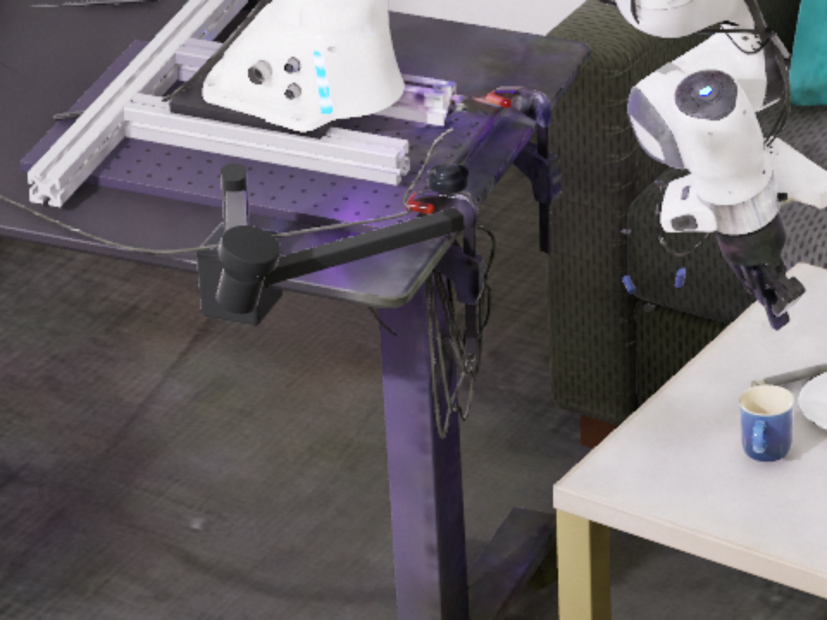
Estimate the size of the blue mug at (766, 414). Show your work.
Actual span ≈ 8.6 cm
Edge pixels: (766, 385), (766, 461)
Apparent span = 461 - 385 = 76 px
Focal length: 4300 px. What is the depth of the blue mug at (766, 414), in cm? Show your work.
Distance from the camera = focal length * actual span / apparent span = 4300 * 8.6 / 76 = 486.6 cm
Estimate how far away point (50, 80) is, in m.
4.983
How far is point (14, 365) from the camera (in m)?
5.882
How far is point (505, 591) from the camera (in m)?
5.235
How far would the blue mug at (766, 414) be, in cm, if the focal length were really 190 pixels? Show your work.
Distance from the camera = focal length * actual span / apparent span = 190 * 8.6 / 76 = 21.5 cm
